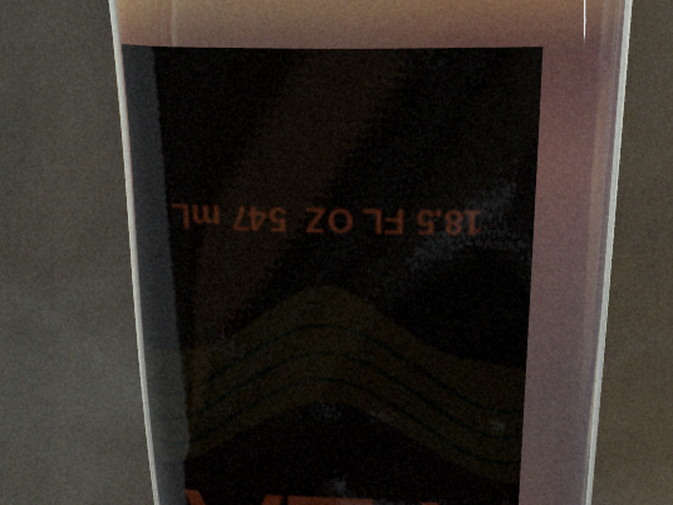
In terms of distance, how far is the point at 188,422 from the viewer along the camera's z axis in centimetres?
12.0

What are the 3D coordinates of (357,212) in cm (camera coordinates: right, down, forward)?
(0.2, -0.4, 10.9)

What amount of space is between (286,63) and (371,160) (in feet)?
0.05

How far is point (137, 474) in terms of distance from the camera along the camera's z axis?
24.8 cm

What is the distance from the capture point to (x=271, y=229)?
11.1 centimetres

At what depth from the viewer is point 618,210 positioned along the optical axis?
207 millimetres

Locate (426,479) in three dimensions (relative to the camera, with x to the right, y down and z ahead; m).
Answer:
(0.011, 0.029, 0.117)

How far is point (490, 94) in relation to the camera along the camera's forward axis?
0.10m

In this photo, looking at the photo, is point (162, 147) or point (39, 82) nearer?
point (162, 147)

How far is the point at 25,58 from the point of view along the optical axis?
20.1 cm

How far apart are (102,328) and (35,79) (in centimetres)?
6.0

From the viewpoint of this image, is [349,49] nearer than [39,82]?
Yes

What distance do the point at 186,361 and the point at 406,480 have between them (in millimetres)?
31

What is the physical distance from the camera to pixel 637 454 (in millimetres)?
237

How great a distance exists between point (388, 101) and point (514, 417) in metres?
0.04

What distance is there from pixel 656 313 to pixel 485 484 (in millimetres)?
118

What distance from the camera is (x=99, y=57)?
200 mm

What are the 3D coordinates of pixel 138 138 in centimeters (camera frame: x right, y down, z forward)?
(-2.3, -1.3, 11.3)

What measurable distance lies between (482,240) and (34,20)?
12.7 cm

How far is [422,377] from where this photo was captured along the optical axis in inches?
4.45
